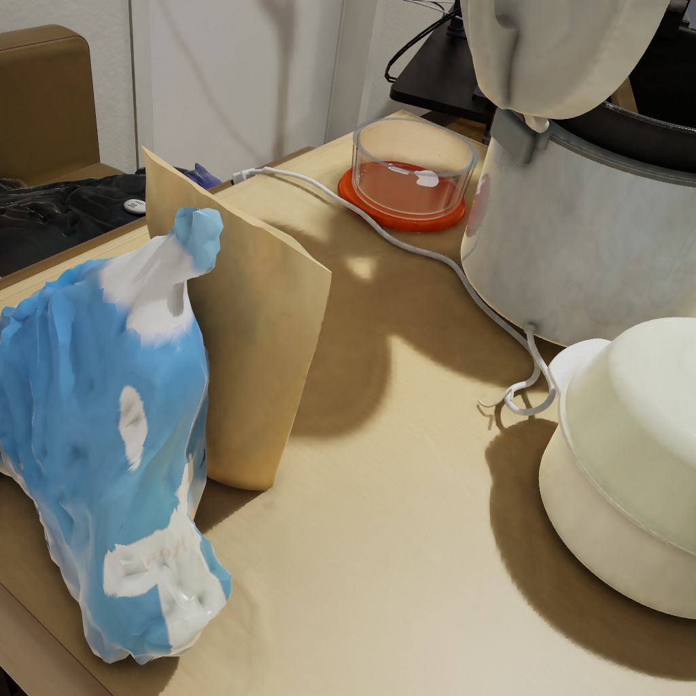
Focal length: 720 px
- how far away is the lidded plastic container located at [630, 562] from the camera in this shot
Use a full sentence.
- The distance from the camera to the lidded plastic container located at [630, 562] comes out to 48.7 cm.
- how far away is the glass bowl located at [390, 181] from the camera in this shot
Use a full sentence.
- The distance from the camera to the glass bowl located at [390, 181] comes out to 80.9 cm.
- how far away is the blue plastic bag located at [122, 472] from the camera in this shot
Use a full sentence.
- The distance from the camera to the blue plastic bag located at [122, 472] comes out to 38.0 cm.
